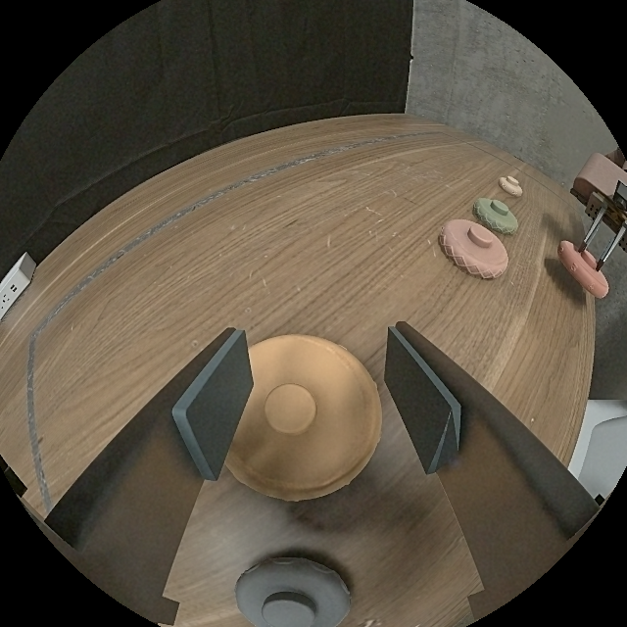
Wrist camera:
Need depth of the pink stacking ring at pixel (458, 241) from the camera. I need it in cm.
approximately 18.0 cm
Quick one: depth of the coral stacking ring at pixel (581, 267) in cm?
approximately 12.7 cm
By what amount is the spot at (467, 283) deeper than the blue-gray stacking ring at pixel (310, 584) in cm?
approximately 11.6 cm
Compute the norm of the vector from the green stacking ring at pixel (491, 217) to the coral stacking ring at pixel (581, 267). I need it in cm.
approximately 12.2 cm
